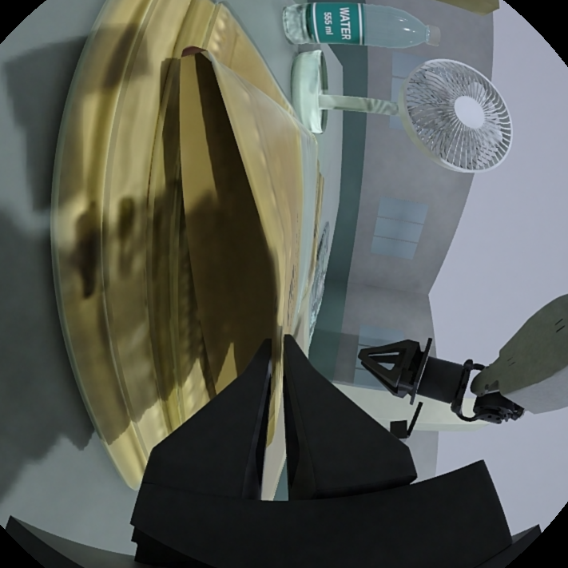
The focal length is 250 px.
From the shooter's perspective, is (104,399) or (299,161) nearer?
(104,399)

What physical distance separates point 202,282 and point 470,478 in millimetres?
95

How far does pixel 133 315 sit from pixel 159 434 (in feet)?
0.223

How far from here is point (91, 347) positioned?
0.068 metres

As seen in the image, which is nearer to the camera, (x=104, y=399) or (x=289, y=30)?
(x=104, y=399)

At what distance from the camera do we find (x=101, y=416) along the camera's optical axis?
7.1cm

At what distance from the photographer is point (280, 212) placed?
93 millimetres

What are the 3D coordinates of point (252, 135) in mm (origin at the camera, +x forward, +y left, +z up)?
(70, 10, 47)

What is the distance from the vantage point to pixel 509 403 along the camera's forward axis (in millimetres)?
197

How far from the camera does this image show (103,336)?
0.073m

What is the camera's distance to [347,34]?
0.615 ft

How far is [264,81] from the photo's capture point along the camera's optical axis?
0.433 ft

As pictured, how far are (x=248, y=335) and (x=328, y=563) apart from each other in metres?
0.133

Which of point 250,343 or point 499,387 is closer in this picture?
point 250,343

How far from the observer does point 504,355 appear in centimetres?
21.2

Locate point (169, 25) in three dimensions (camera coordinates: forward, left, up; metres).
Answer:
(0.055, 0.045, 0.105)

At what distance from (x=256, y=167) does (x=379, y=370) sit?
1.047 ft

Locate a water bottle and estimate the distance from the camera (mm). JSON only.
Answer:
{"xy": [407, 32], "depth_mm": 161}
